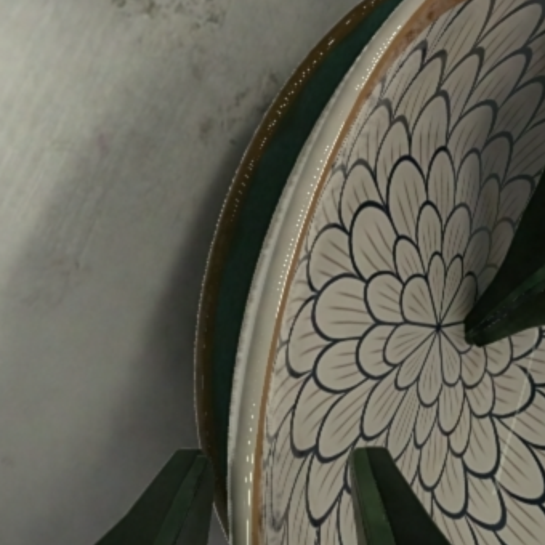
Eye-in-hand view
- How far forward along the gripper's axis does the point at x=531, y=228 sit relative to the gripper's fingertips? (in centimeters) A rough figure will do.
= 6
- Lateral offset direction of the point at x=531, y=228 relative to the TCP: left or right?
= right
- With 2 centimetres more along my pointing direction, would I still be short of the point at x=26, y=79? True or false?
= true
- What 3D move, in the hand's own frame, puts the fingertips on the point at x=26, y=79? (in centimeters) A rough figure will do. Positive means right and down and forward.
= (-6, -8, 4)
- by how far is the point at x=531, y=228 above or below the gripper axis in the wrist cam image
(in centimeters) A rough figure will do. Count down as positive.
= -4
